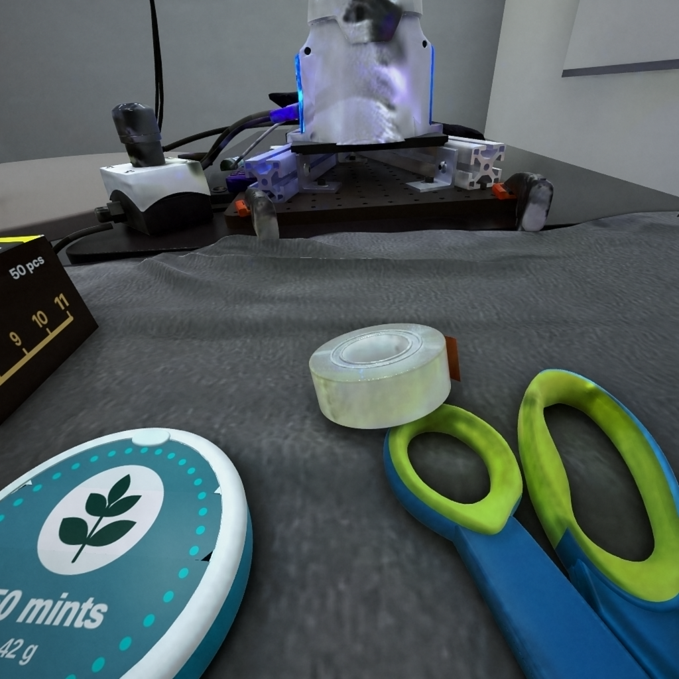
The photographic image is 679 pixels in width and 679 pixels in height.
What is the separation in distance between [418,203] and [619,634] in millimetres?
334

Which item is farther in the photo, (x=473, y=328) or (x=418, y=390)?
(x=473, y=328)

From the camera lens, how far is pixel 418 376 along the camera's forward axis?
0.120m

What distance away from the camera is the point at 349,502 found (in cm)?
11.7

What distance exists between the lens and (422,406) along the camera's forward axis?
0.123 metres

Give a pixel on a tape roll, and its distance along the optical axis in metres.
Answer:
(381, 374), 0.119 metres

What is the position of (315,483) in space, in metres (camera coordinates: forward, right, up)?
(0.121, -0.008, -0.048)

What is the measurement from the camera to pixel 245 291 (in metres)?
0.240

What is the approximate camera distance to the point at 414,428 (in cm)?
12.9

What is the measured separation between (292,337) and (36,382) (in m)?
0.123

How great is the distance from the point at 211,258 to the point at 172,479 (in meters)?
0.210

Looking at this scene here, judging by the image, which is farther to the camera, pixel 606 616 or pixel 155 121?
pixel 155 121

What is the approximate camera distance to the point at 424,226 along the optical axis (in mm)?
332

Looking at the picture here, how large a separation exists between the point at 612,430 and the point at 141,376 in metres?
0.197

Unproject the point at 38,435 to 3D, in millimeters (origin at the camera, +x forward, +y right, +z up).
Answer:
(151, -125, -40)

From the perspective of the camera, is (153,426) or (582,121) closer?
(153,426)

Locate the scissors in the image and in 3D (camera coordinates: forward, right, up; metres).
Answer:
[607,631], at (0.078, 0.057, -0.062)

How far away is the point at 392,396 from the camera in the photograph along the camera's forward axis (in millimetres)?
119

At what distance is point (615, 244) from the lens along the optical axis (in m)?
0.277
